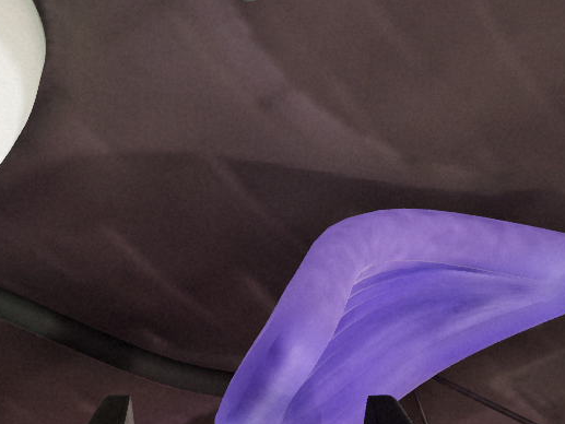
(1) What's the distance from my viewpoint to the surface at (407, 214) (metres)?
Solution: Its depth is about 0.123 m.
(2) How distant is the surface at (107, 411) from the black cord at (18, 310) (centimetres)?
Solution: The distance is about 3.8 cm.
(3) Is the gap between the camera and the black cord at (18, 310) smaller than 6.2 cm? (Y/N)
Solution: N
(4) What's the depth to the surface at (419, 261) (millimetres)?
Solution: It's about 127 mm away.
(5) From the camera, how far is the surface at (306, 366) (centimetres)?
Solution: The camera is 10.1 cm from the surface at (306, 366).
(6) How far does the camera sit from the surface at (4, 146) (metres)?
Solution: Depth: 0.095 m.
